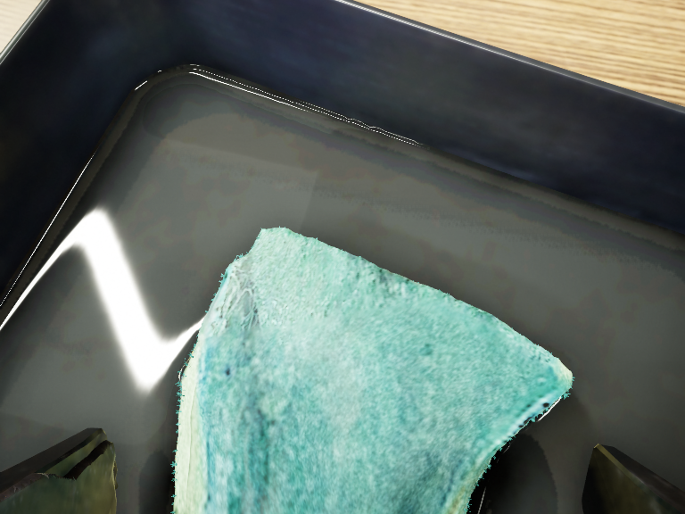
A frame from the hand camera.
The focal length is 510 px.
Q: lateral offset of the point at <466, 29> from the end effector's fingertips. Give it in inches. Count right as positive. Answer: 1.3
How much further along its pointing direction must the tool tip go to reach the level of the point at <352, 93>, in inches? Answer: 2.3
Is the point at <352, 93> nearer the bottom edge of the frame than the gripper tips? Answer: no
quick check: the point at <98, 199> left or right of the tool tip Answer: left
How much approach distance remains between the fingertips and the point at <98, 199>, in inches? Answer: 1.9
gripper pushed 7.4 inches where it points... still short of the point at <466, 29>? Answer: no
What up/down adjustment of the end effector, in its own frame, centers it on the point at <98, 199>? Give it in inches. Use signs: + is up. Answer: 1.4
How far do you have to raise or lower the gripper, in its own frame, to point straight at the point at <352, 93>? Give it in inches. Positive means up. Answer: 2.4
